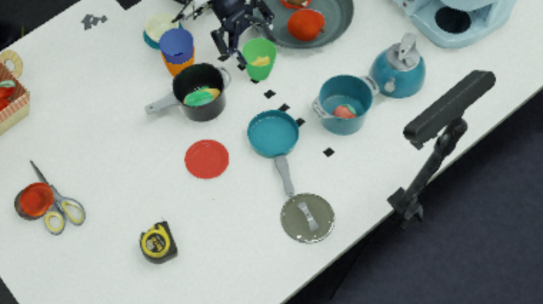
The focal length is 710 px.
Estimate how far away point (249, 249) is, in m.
1.458
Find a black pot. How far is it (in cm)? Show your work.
Location: (207, 76)
Edges: (184, 115), (193, 64)
Size in pixels = √((193 − 184)² + (115 − 64)²) = 52 px
Real size ≈ 11.8 cm
Distance = focal length × real size ÷ size in pixels = 710 × 11.8 ÷ 52 = 161.1 cm
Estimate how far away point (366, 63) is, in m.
1.651
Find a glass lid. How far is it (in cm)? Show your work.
Location: (302, 219)
Edges: (280, 218), (334, 218)
Size in pixels = 334 − 280 = 54 px
Real size ≈ 11.1 cm
Distance = focal length × real size ÷ size in pixels = 710 × 11.1 ÷ 54 = 145.9 cm
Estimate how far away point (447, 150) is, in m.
1.198
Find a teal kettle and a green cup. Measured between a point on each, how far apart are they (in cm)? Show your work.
Teal kettle: pixel (389, 80), depth ≈ 155.8 cm
Green cup: pixel (266, 49), depth ≈ 163.1 cm
Difference in the image plane ≈ 27.4 cm
Depth difference = 163.1 − 155.8 = 7.3 cm
Distance = √(difference in the image plane² + depth difference²) = √(27.4² + 7.3²) = 28.4 cm
